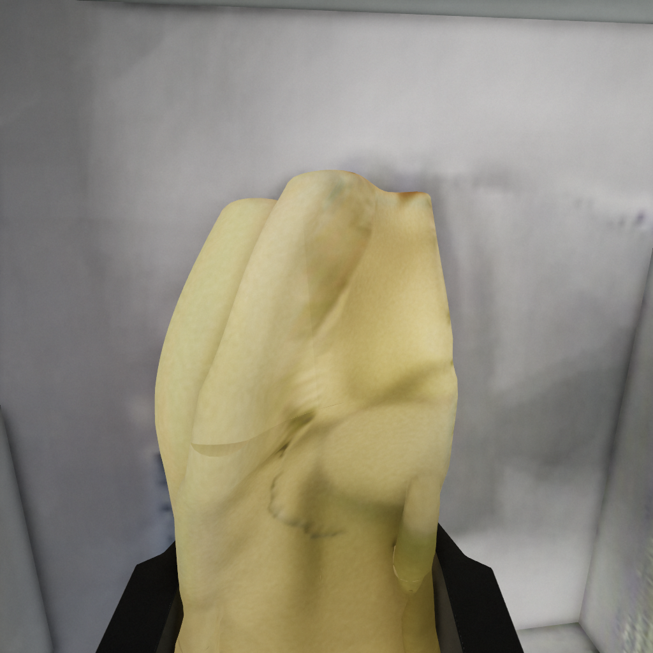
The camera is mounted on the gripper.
> Looking at this photo, what's the depth of the spot at pixel x=349, y=502? A rough figure will do.
5 inches
> At what distance from the camera does the yellow folded cloth at x=324, y=342 appear? A rough figure will do.
4 inches
> What's the depth of the spot at pixel x=466, y=271 in this frame? A rough figure will do.
7 inches
> So how far away from us is the spot at pixel x=370, y=262 in this picture? A rough figure will do.
5 inches
> Estimate how far from the lens the spot at pixel x=651, y=122 is. A rough figure will do.
7 inches
> Report the point-to-point distance between the spot at pixel x=146, y=262 and the yellow folded cloth at x=324, y=342. A rough figure will do.
3 inches
> How far are the spot at pixel x=349, y=502 and the spot at pixel x=468, y=276 from each other? A rough figure will do.
3 inches
